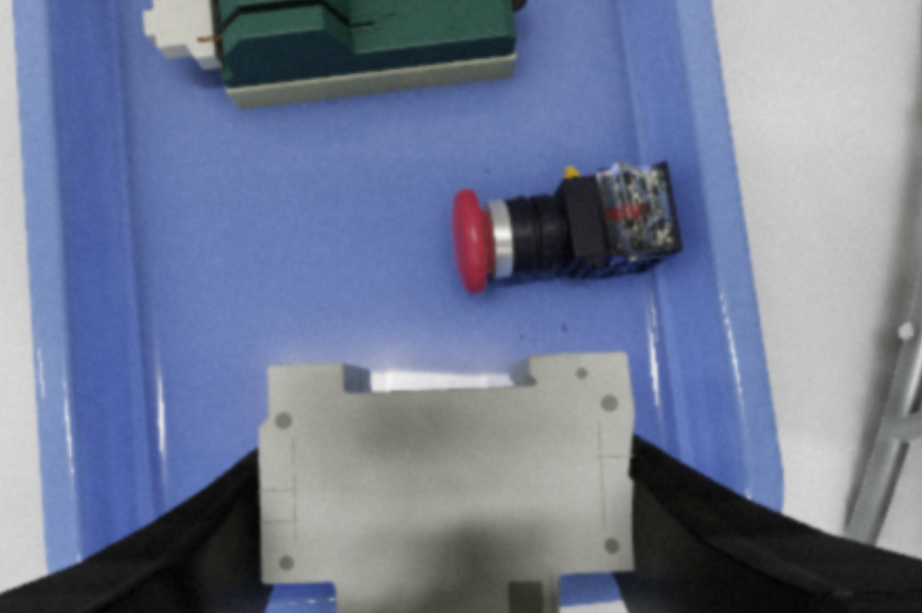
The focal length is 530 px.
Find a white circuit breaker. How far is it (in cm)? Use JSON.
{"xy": [431, 540], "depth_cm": 10.1}
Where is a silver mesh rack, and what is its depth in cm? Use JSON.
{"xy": [878, 475], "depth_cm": 20.2}
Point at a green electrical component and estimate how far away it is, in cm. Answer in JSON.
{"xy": [261, 19], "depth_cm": 18.5}
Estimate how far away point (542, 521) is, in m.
0.10
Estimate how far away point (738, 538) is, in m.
0.08
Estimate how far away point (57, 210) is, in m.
0.19
